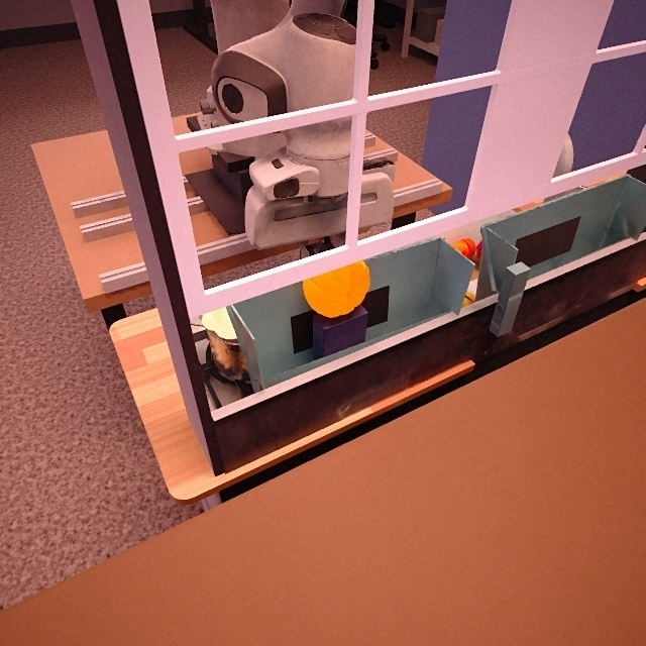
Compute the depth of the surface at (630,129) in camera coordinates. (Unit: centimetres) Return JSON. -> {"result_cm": 117.1}
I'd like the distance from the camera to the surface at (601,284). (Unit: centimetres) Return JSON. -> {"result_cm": 70.7}
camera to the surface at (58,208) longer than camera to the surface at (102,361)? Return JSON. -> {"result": false}
